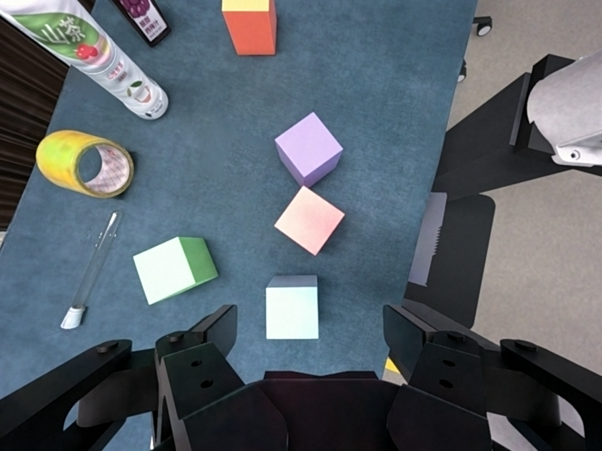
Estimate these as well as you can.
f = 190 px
[INFO] Euclidean the white bottle at pixel [72, 30]–the green cube at pixel [156, 269]: 28.4 centimetres
[INFO] the yellow tape roll at pixel [64, 164] ↔ the light blue cube at pixel [286, 309] distance: 35.4 centimetres
[INFO] range the dark juice bottle at pixel [153, 33] to pixel [301, 34]: 26.4 centimetres
[INFO] pixel [355, 73] ↔ the purple cube at pixel [320, 151] distance: 20.3 centimetres
